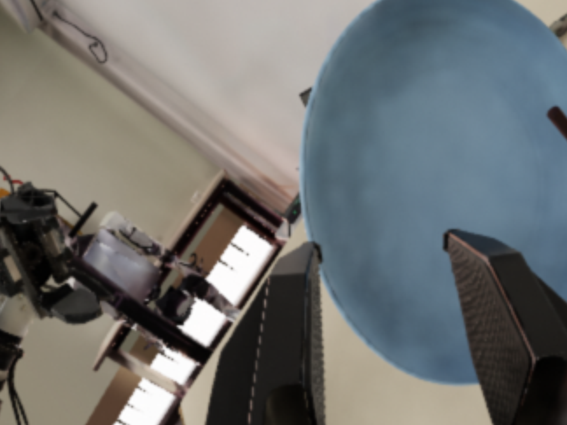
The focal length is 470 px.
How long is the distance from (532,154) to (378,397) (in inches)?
8.53

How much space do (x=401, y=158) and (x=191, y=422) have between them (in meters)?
0.57

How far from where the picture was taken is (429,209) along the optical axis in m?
0.21

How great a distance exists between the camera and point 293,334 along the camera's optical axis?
2.60 inches

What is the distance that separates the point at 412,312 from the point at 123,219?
164.5 centimetres

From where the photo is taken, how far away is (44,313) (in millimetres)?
310

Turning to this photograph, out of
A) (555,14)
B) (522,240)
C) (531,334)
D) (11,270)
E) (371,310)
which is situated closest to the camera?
(531,334)

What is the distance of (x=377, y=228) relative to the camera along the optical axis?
0.20 metres

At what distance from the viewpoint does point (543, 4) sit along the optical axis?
0.48 m

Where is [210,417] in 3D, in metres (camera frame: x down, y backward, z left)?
(0.029, -0.061, 0.011)

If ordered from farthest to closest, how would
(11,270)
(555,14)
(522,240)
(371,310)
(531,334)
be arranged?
(555,14), (11,270), (522,240), (371,310), (531,334)

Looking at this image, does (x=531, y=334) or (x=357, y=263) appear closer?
(x=531, y=334)

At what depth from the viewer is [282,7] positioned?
1.06 metres

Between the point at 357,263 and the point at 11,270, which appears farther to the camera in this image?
the point at 11,270

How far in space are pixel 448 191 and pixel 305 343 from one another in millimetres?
167

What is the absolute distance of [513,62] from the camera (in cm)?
22.4

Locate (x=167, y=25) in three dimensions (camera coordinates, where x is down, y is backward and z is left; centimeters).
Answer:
(-71.9, -167.3, 46.4)

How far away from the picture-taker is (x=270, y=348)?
0.06 meters

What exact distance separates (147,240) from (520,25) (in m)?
1.72

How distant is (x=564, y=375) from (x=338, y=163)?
0.483ft

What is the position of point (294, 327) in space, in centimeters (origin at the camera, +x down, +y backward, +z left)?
(1.7, -6.7, -0.2)

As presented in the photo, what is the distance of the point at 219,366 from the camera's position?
2.76 inches

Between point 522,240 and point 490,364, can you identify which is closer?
point 490,364
